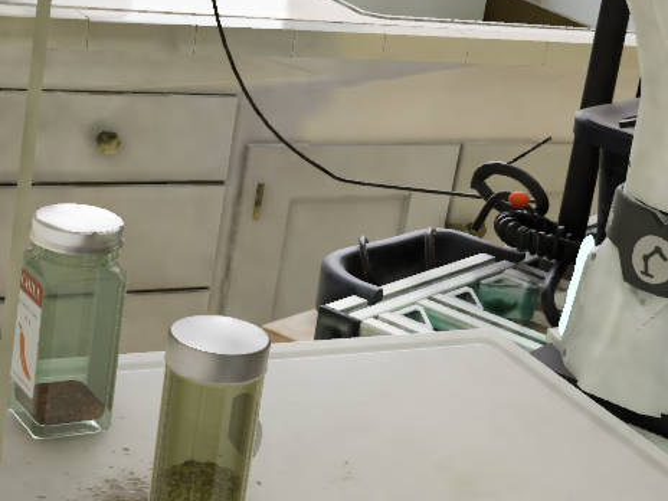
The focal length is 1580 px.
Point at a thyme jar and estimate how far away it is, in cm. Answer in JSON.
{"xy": [228, 403], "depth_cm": 67.3}
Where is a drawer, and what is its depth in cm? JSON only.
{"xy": [97, 147], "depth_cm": 210.3}
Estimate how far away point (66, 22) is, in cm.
200.0
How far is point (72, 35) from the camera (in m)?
2.010
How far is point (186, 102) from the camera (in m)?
2.155
